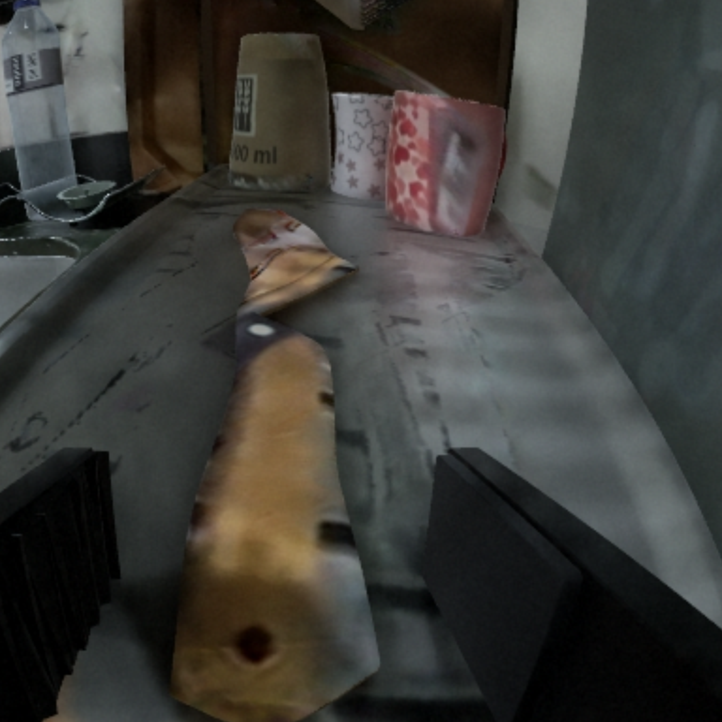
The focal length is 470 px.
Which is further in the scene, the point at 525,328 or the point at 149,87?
the point at 149,87

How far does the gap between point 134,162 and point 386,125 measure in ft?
0.897

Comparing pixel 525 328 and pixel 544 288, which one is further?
pixel 544 288

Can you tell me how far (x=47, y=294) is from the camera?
16.8cm

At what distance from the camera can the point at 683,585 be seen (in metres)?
0.099

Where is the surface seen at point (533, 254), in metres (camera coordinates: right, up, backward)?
(0.106, 0.066, -0.274)

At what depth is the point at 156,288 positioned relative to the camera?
0.193 meters

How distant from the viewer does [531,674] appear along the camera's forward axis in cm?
4.6

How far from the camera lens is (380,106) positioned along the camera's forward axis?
311mm

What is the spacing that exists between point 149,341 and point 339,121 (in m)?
0.257

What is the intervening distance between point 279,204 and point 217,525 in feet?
0.882

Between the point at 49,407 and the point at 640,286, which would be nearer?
the point at 49,407

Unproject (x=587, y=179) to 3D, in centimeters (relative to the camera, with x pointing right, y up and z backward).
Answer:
(20.7, 16.3, -37.2)

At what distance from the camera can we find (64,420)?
0.395 ft

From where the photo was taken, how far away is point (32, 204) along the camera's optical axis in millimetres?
348

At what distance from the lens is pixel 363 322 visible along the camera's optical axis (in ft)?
0.616

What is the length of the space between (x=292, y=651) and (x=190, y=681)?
0.020 meters
